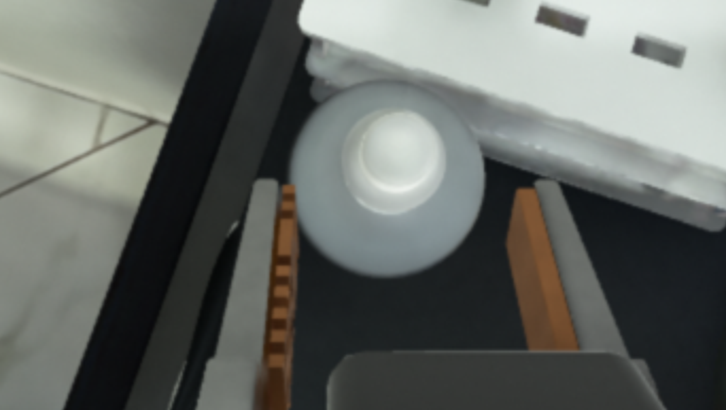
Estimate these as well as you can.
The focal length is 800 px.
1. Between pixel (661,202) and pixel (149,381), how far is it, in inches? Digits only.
6.1
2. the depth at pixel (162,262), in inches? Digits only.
6.7
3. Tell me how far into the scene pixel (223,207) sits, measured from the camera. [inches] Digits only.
8.1
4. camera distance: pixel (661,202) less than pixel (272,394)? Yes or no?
No
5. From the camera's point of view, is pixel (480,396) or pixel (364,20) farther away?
pixel (364,20)
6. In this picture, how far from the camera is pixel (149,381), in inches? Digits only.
7.3
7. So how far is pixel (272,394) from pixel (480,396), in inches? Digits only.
2.4
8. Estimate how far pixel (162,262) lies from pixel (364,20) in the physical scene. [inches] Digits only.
2.7
